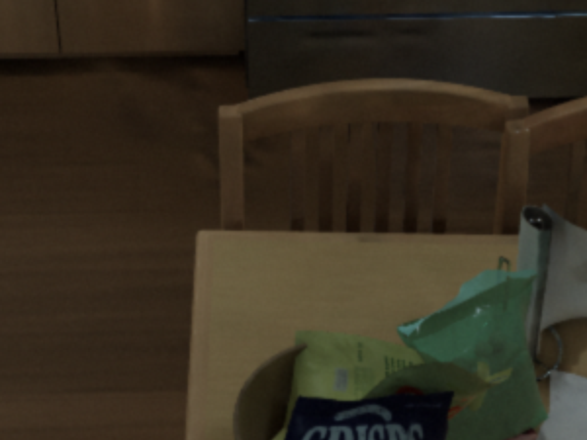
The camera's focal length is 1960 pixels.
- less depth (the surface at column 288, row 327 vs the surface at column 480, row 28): the surface at column 288, row 327
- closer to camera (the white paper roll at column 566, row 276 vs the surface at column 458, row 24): the white paper roll at column 566, row 276
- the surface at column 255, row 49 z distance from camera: 13 feet
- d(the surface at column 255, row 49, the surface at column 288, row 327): 4 feet
